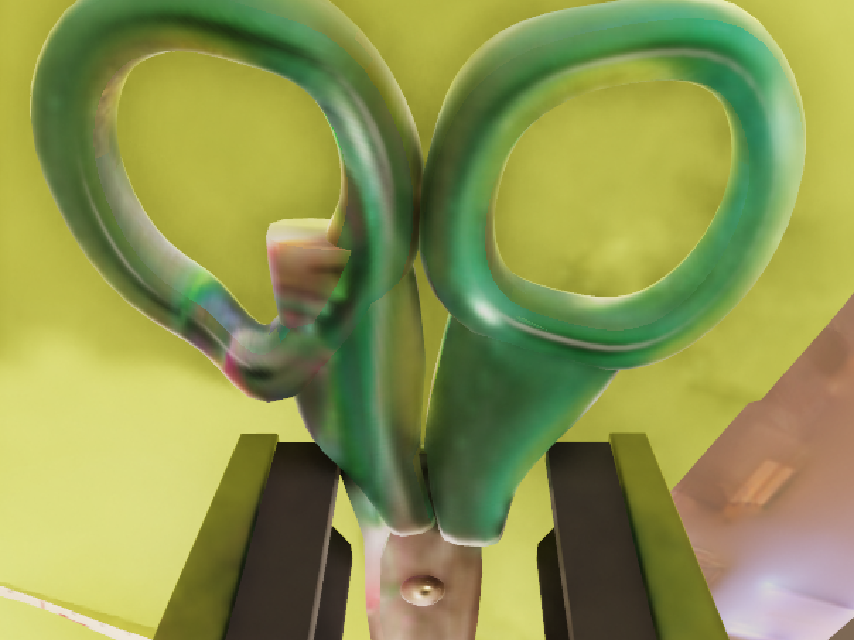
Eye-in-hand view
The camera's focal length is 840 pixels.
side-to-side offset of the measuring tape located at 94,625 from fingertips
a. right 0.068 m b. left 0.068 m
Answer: b
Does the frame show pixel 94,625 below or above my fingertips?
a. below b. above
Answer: a
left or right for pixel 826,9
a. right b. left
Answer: a
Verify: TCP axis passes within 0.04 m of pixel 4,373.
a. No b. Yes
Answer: a
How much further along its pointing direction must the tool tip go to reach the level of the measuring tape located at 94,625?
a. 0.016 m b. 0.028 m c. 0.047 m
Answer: b
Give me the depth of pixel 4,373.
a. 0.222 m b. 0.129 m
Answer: b
